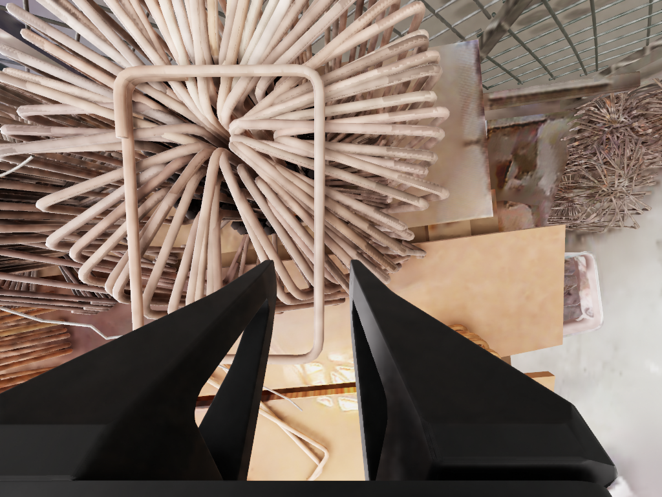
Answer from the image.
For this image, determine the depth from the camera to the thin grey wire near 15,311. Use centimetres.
It's roughly 21.1 centimetres from the lens.

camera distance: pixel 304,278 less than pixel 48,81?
no

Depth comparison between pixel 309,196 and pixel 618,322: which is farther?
Pixel 618,322 lies farther out.

